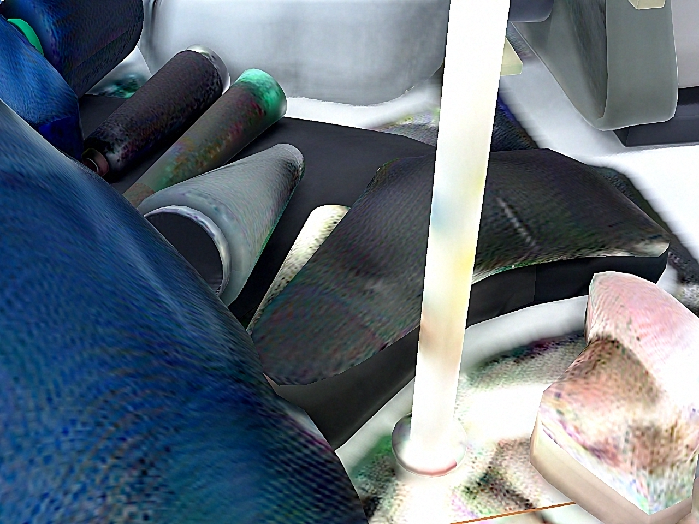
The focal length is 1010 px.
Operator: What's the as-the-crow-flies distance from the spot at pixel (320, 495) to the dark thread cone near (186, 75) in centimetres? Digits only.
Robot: 27.5
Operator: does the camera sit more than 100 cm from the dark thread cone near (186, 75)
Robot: no
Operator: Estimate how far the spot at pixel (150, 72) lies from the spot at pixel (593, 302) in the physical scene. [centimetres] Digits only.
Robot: 31.0
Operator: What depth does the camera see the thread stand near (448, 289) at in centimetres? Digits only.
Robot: 33.4
